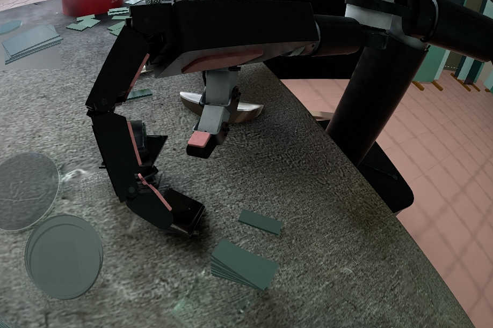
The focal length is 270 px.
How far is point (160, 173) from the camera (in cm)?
38.4
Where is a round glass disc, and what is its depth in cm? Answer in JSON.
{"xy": [26, 199], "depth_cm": 28.4}
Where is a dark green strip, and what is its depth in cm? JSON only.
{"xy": [268, 225], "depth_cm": 35.3}
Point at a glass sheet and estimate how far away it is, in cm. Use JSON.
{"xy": [22, 43], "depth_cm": 53.5}
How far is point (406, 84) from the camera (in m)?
0.65
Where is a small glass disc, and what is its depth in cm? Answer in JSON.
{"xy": [72, 247], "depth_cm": 25.3}
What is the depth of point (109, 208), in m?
0.32
